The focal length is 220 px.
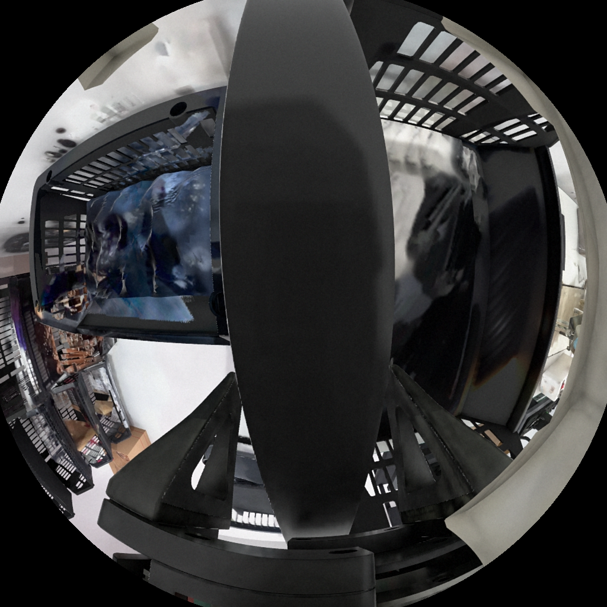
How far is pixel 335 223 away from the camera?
0.036 m

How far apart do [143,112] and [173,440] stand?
34.4 centimetres

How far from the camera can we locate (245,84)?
2.9 centimetres

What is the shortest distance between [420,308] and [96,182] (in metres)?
0.730

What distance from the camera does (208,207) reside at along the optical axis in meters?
0.302

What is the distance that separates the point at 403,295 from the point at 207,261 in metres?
0.283

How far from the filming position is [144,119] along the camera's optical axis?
0.504 feet

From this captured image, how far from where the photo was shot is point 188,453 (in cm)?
4.8

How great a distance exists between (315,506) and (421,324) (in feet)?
0.708

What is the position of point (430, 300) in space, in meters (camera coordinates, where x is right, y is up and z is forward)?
(0.140, 0.003, 0.216)

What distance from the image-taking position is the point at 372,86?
0.098 feet

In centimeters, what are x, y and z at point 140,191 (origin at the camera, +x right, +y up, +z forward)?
(-29.7, 20.4, 28.8)

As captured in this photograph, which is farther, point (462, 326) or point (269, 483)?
point (462, 326)

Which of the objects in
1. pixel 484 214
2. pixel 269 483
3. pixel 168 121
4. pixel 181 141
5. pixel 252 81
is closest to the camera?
pixel 252 81

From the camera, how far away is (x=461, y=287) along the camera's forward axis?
214 mm

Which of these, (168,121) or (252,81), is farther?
(168,121)

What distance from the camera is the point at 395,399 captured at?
0.275 feet
